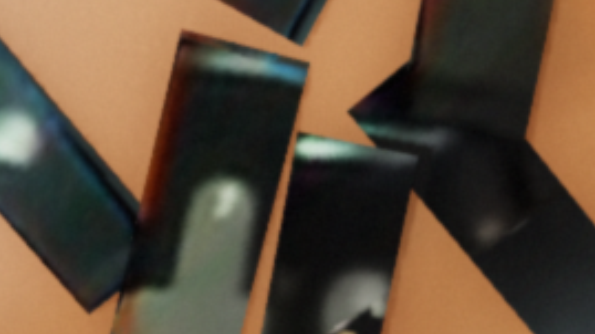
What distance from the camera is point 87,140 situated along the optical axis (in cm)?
22.2

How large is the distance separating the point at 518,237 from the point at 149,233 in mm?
64

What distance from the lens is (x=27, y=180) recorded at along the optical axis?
0.223 m

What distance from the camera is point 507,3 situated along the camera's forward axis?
0.210 metres

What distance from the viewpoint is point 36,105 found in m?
0.221

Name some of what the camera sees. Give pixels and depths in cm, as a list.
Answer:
- glossy black plate (173,257): 22.2 cm

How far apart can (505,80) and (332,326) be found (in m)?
0.053

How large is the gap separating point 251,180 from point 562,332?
6.2 centimetres

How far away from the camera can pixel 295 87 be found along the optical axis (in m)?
0.217

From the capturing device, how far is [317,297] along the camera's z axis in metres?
0.222

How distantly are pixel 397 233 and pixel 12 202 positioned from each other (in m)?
0.067

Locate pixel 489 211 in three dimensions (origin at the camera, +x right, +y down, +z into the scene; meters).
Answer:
(0.034, 0.008, 0.218)

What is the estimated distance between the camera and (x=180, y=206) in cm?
22.0

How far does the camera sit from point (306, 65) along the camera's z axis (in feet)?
0.708

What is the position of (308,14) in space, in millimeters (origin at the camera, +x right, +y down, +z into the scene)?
(2, -26, 214)
